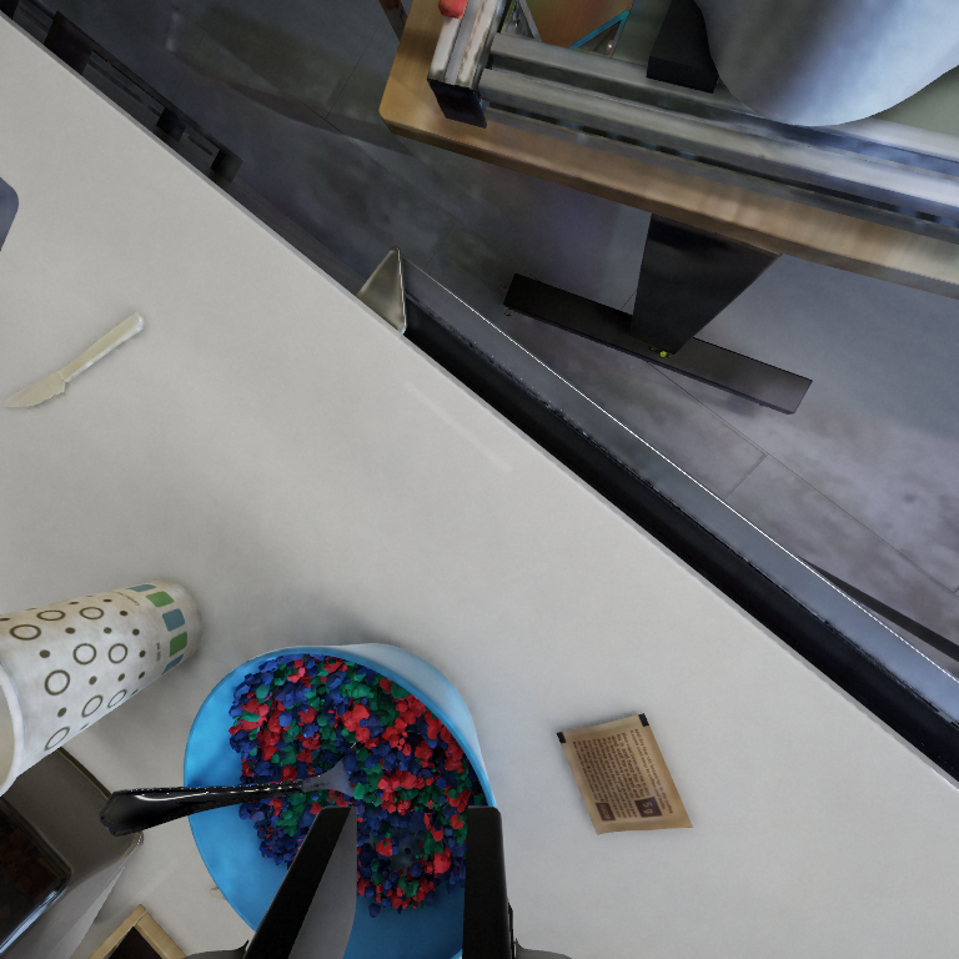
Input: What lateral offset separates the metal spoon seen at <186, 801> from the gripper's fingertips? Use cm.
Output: About 14.3 centimeters to the left, I think.
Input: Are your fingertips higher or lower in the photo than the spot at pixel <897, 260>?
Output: The fingertips are lower in the photo.
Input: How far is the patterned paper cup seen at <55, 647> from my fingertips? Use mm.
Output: Something like 243 millimeters.
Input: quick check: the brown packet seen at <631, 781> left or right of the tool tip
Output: That's right.
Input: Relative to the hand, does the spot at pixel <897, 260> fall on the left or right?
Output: Right, no doubt.
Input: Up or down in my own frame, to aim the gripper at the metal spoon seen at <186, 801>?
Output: To aim directly at the metal spoon seen at <186, 801>, the end effector must shift, in its own frame, down.
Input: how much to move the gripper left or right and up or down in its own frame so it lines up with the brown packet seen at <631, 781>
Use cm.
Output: It's 9.6 centimeters to the right and 8.0 centimeters down.
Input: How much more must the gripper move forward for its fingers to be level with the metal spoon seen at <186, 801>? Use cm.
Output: That'd be 15.6 centimeters.
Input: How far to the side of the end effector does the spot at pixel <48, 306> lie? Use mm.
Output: 296 millimeters to the left, approximately.
